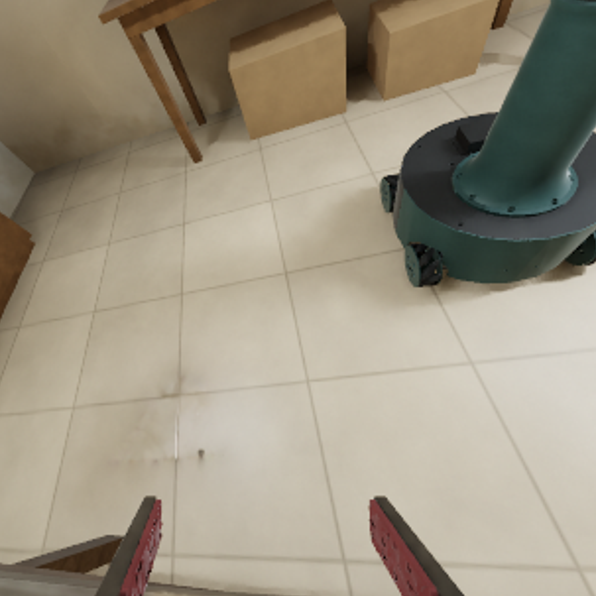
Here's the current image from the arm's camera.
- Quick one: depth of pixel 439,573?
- About 0.11 m from the camera.
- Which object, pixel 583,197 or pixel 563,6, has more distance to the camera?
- Pixel 583,197 lies farther out.
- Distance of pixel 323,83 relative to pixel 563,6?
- I'd say 1.08 m.
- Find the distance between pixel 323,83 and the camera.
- Estimated at 1.37 m.
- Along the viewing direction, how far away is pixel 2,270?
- Its depth is about 1.20 m.
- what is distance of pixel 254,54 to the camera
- The depth is 1.23 m.
